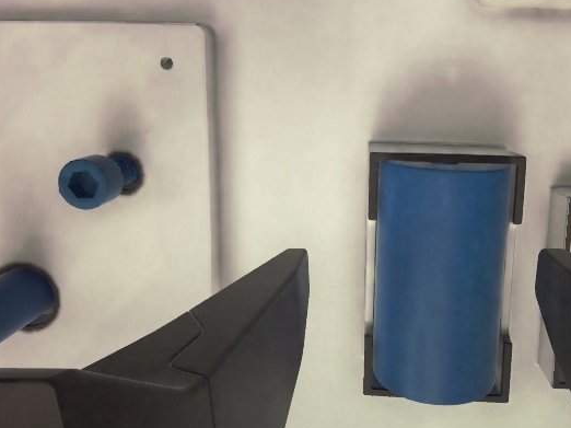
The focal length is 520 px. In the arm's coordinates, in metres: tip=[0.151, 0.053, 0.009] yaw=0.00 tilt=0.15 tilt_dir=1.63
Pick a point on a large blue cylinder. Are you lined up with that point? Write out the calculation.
Large blue cylinder: pixel (431, 211)
Going straight down, the gripper lands at: (415, 250)
Error right in the picture ≈ 0.003 m
Error up in the picture ≈ 0.009 m
Picture right, in the arm's axes = (cos(yaw), sin(yaw)) = (cos(0.00), sin(0.00)) = (1.000, 0.000)
Picture up, in the arm's axes = (-sin(yaw), cos(yaw)) = (0.000, 1.000)
Move = error right × picture right + error up × picture up = 0.003 × (1.000, 0.000) + 0.009 × (0.000, 1.000) = (0.003, 0.009) m
Goal = tip + move = (0.151, 0.053) + (0.003, 0.009) = (0.154, 0.062) m
Length of the move = √(0.003² + 0.009²) = 0.009 m
Lined up (within 0.02 m)? 0.009 < 0.02, so yes
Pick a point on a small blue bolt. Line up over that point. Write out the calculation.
Small blue bolt: pixel (103, 178)
Going straight down, the gripper lands at: (415, 250)
Error right in the picture ≈ -0.074 m
Error up in the picture ≈ 0.016 m
Picture right, in the arm's axes = (cos(yaw), sin(yaw)) = (cos(0.00), sin(0.00)) = (1.000, 0.000)
Picture up, in the arm's axes = (-sin(yaw), cos(yaw)) = (0.000, 1.000)
Move = error right × picture right + error up × picture up = -0.074 × (1.000, 0.000) + 0.016 × (0.000, 1.000) = (-0.074, 0.016) m
Goal = tip + move = (0.151, 0.053) + (-0.074, 0.016) = (0.077, 0.069) m
Length of the move = √((-0.074)² + 0.016²) = 0.076 m
Lined up to begin with (within 0.02 m)? 0.076 ≥ 0.02, so no
